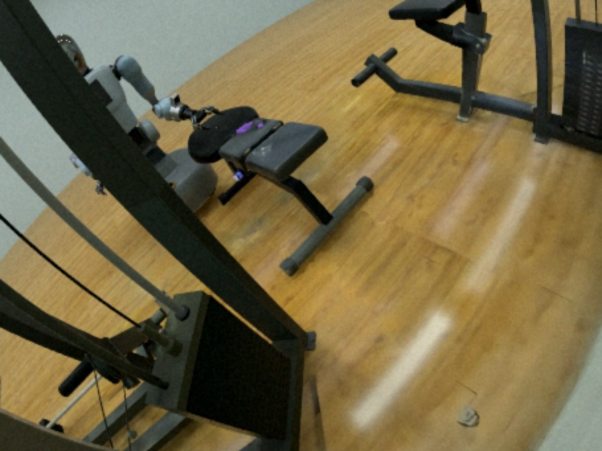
| point (294, 323) distance to camera (meters) | 1.011 |
| closer: point (250, 152) or point (45, 94) | point (45, 94) |
| 3D distance between point (250, 152) and point (183, 191) (meters) | 0.682 |
| point (294, 323) to point (168, 162) dist (meters) | 1.213 |
| deeper of point (168, 162) and point (471, 8) | point (168, 162) |
